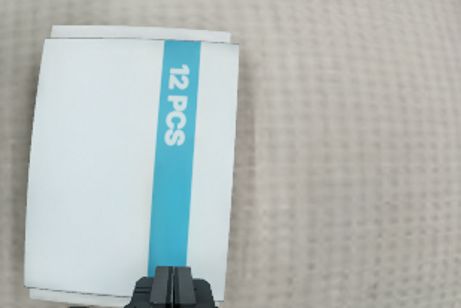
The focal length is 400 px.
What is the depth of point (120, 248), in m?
0.178
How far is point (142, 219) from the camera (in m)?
0.179
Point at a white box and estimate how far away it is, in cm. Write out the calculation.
Position in the image: (164, 154)
Edges: (29, 160), (232, 173)
Apparent size = sqrt((232 - 29)**2 + (173 - 160)**2) = 203 px
True size ~ 9.6 cm
Distance = focal length * true size / apparent size = 400 * 9.6 / 203 = 18.9 cm
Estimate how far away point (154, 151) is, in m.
0.181
